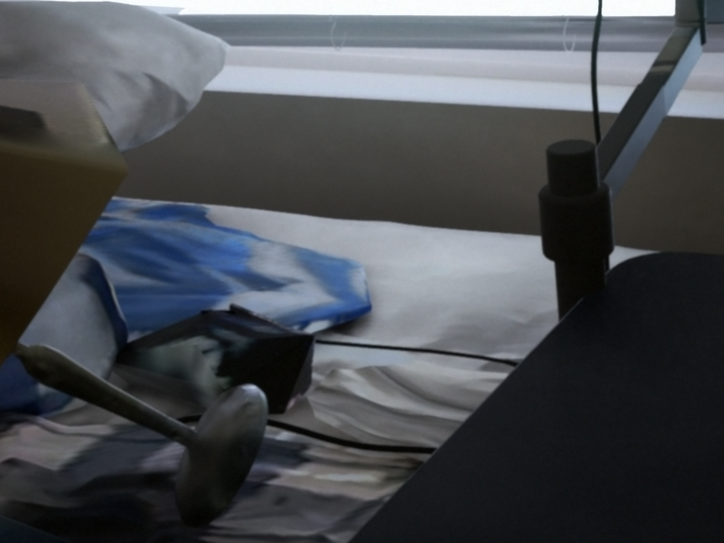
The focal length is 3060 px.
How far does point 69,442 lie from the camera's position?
264.0 cm

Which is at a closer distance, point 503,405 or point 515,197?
point 503,405

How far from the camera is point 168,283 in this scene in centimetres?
293.0

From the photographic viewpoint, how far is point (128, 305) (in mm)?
2882

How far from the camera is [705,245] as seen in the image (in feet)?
10.215

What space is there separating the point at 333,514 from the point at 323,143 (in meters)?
0.885

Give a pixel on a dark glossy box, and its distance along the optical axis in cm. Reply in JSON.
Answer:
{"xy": [187, 374], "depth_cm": 268.8}

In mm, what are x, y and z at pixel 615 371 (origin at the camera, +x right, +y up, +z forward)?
(150, -60, 1817)

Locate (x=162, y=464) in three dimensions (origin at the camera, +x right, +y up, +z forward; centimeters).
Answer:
(-16.7, -16.2, 256.5)

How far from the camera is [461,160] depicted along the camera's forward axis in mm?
3210

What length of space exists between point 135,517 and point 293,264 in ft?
1.840

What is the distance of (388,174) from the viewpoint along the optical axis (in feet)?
10.687

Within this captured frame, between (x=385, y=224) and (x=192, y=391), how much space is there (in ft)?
1.589

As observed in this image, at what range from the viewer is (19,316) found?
7.255ft

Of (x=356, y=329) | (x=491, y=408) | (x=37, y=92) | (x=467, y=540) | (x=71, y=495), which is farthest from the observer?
(x=356, y=329)

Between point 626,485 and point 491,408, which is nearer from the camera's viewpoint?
point 626,485

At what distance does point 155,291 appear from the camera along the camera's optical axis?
2.911m

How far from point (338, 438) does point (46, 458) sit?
0.270 m
